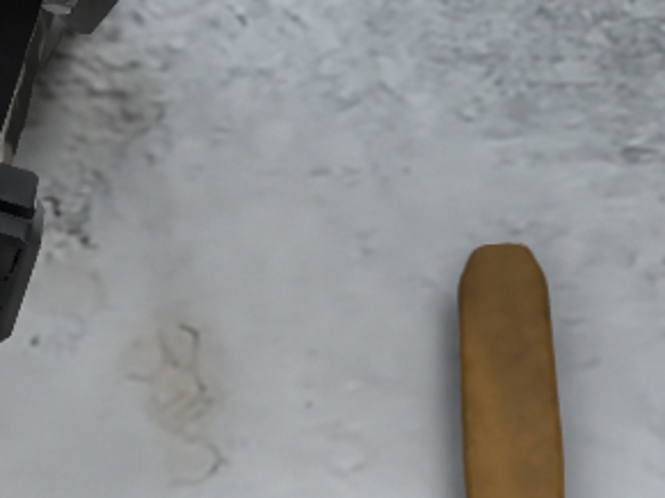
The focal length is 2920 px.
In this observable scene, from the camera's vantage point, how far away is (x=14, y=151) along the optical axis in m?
0.81

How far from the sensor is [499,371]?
2.449 feet

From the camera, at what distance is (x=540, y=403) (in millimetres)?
741

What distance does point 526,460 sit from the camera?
0.73 m

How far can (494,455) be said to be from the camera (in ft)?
2.41

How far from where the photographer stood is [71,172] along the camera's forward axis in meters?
0.81

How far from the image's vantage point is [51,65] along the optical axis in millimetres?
828

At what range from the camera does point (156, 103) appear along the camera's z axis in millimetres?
818

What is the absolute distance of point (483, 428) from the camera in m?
0.74
